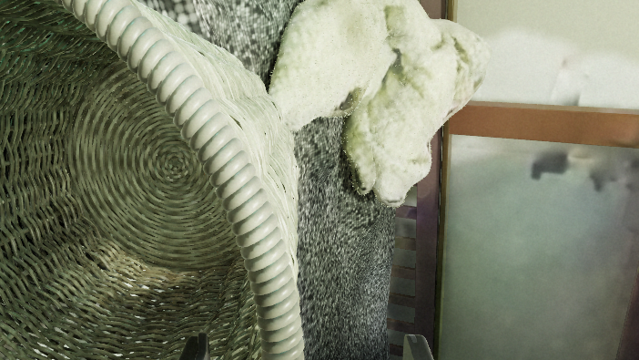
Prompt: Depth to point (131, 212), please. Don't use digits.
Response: forty-three centimetres

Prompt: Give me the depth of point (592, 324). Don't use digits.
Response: one hundred fifty-one centimetres

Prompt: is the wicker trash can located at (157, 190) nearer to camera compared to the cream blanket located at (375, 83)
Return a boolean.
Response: true

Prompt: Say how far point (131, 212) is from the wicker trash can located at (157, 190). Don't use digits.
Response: three centimetres

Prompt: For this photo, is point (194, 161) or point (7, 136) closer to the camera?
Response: point (7, 136)

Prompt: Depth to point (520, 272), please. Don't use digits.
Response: one hundred fifty-two centimetres

